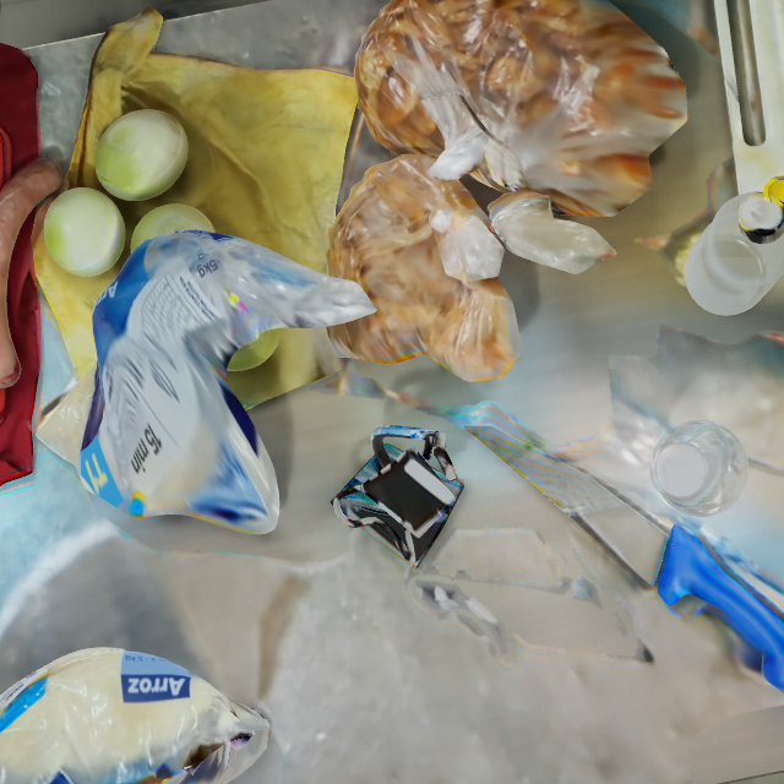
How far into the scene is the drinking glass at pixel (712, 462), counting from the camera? I'd estimate 2.50 m.
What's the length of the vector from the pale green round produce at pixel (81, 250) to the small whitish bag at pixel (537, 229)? I get 0.39 m.
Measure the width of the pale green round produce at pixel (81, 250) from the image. I'd estimate 0.07 m.
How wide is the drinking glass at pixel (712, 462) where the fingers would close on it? 0.08 m or so.
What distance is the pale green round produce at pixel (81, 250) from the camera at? 2.47 m, roughly.
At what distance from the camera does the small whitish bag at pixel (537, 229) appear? It's roughly 2.40 m from the lens.
